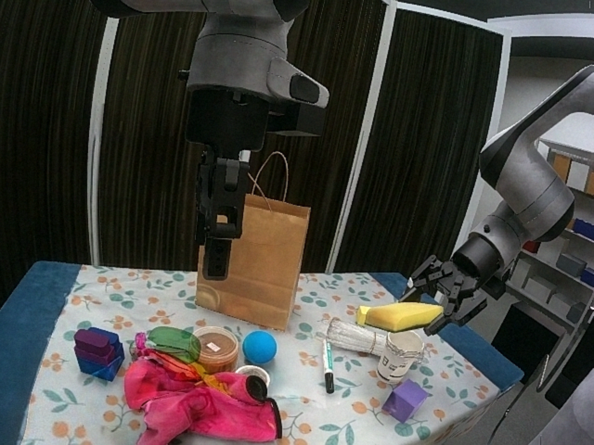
- Is the camera more than 100 cm away from the brown paper bag at (276, 247)? Reply YES or NO.
- NO
- From this vantage point, how far off is the purple blue block at (92, 345)? A rough figure will do.
- roughly 35 cm
- Give me the depth of point (131, 6). A rough figure will do.
- roughly 16 cm
- Find the real distance, not the image one, between the yellow sponge at (415, 316) and the brown paper bag at (276, 247). A rough figure will do.
- roughly 29 cm
- Find the depth of the colourful toy at (176, 353). A rough figure will do.
- roughly 39 cm
